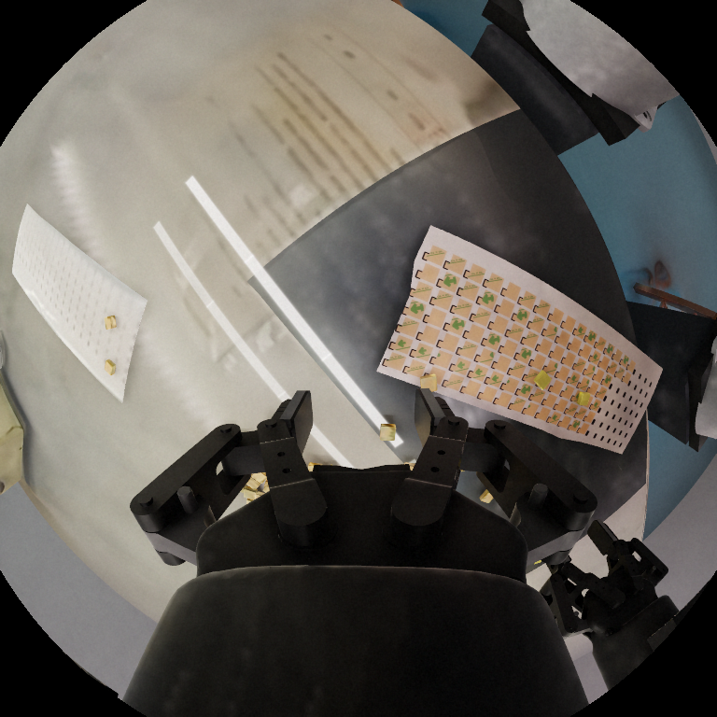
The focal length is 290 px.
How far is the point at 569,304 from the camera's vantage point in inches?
6.69

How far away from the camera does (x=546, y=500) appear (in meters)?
0.064

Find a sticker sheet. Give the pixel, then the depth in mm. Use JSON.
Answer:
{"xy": [493, 360], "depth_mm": 183}

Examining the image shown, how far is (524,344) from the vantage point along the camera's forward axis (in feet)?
0.587

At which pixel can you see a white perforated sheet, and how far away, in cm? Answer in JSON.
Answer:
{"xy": [71, 292], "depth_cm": 17.1}

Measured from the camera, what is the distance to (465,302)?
6.79 inches

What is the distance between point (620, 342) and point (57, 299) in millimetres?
539

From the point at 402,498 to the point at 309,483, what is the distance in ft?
0.076

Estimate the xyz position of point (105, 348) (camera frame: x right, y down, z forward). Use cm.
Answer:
(-22.4, -0.9, 18.5)

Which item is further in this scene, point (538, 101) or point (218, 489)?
point (538, 101)

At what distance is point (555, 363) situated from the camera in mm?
182

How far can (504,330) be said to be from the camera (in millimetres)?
177

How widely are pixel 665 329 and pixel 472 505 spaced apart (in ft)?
1.669

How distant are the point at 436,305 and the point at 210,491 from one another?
15.7cm

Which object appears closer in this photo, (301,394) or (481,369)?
(301,394)

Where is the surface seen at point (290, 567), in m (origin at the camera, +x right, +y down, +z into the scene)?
(-0.008, 0.025, 0.028)

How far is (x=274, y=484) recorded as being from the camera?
0.069m

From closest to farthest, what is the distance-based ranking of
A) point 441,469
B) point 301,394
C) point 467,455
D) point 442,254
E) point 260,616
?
point 260,616 < point 441,469 < point 467,455 < point 301,394 < point 442,254

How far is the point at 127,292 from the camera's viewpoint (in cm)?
17.3
